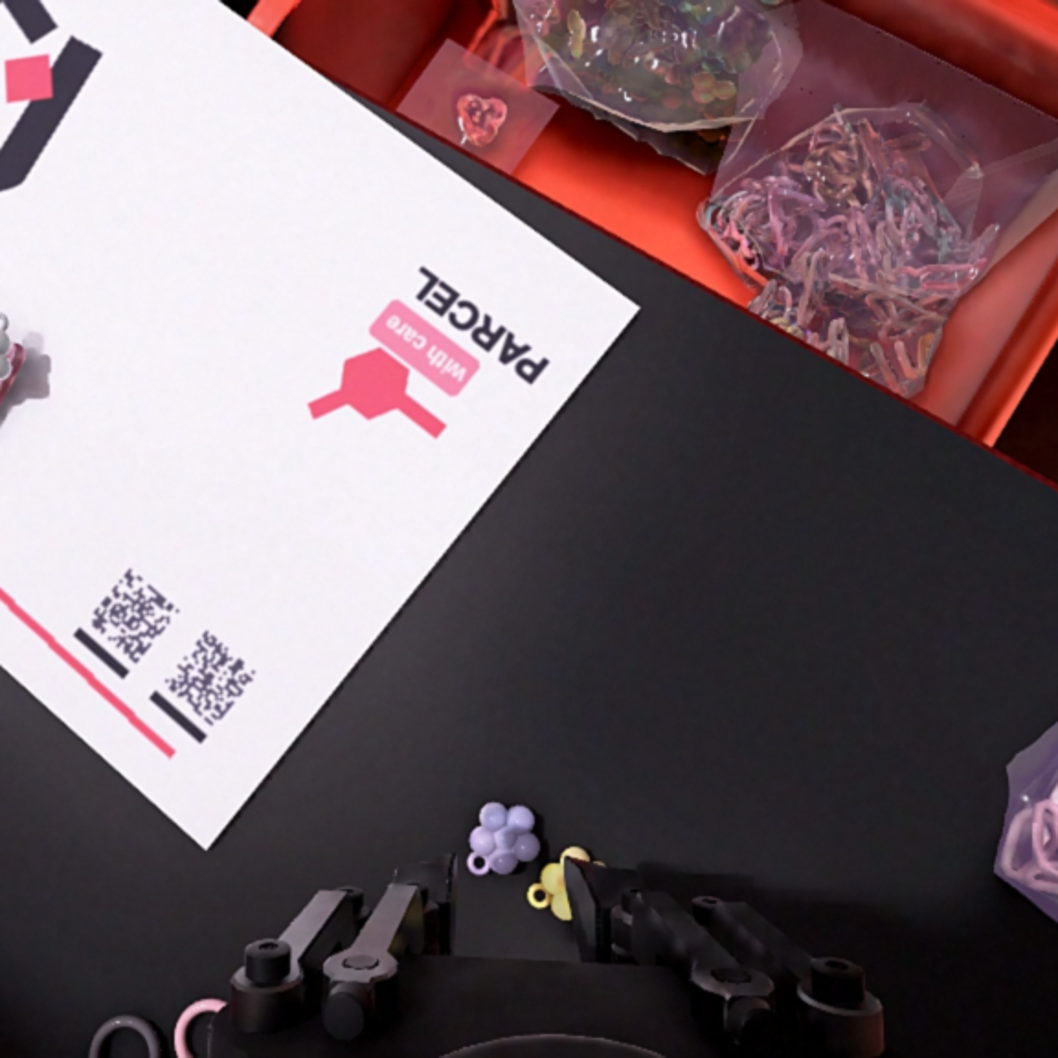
camera range to the flower charm at pixel (511,829): 10 inches
